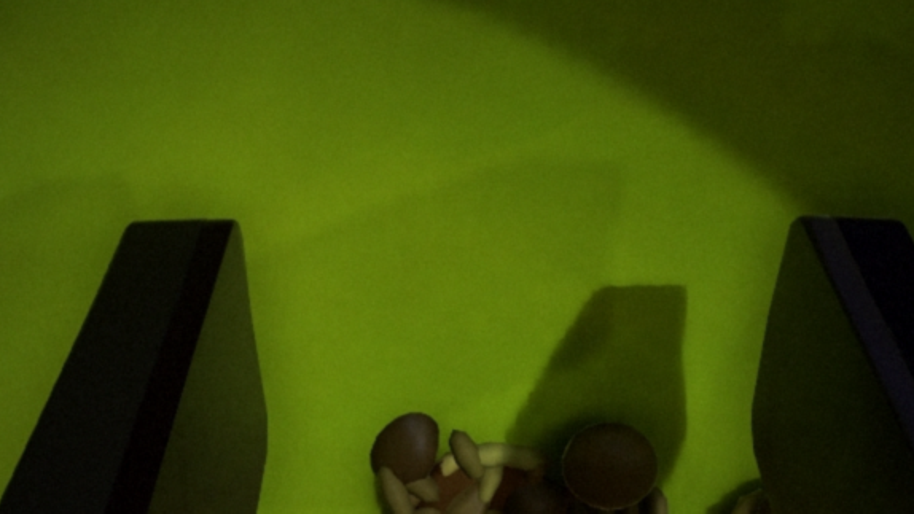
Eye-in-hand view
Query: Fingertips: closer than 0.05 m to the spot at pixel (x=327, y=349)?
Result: Yes
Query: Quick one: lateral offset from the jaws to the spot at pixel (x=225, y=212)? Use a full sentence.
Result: Measured left/right from the fingertips, the spot at pixel (x=225, y=212) sits 2.3 cm to the left.
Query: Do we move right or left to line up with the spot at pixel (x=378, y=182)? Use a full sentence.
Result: The lateral correction needed for the spot at pixel (x=378, y=182) is to the left.
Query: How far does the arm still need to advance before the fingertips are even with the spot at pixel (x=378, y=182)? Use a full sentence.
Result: To be level with the spot at pixel (x=378, y=182), the gripper must still advance 1.5 cm.
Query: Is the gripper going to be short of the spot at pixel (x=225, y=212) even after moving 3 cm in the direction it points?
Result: No
